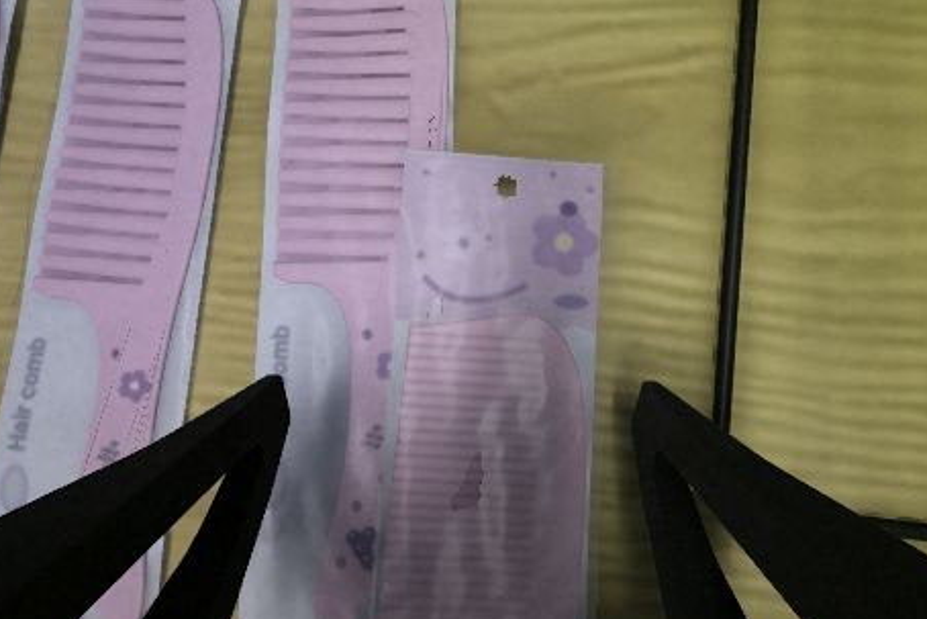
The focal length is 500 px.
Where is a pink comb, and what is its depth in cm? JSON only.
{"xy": [515, 413], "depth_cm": 13.8}
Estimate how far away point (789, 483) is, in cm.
6.9
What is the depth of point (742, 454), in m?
0.077
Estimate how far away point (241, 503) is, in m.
0.096
